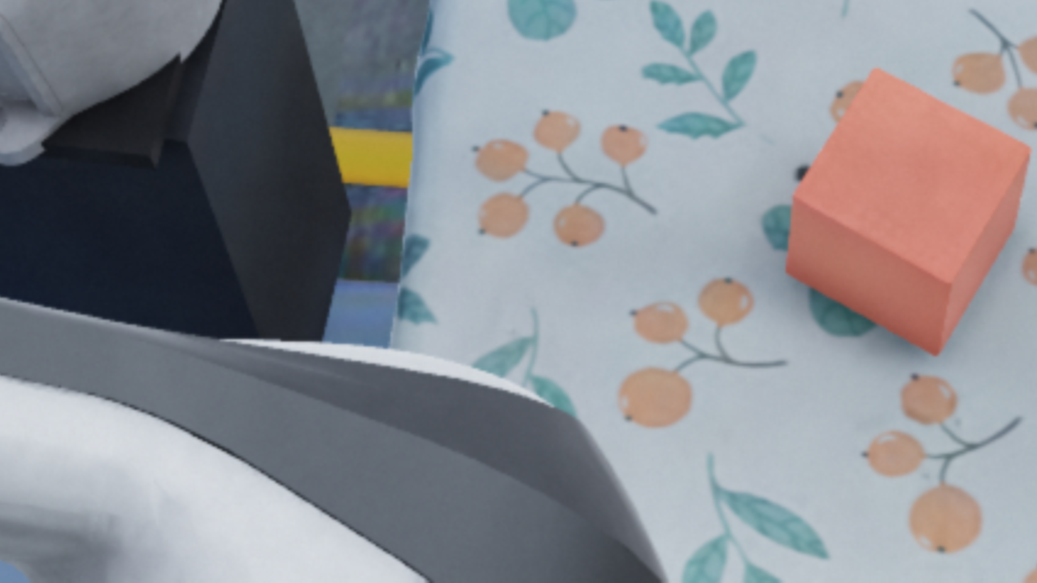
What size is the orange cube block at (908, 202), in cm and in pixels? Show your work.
Physical size ~ 9.4 cm
Edges: (849, 309), (960, 109)
Apparent size = sqrt((960 - 849)**2 + (309 - 109)**2) = 229 px
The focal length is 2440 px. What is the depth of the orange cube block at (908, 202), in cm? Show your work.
Depth = focal length * physical size / apparent size = 2440 * 9.4 / 229 = 100.2 cm
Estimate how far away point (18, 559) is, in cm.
38.3
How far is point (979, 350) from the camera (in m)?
0.976
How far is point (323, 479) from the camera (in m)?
0.369
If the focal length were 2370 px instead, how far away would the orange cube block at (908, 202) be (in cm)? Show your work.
Depth = focal length * physical size / apparent size = 2370 * 9.4 / 229 = 97.3 cm
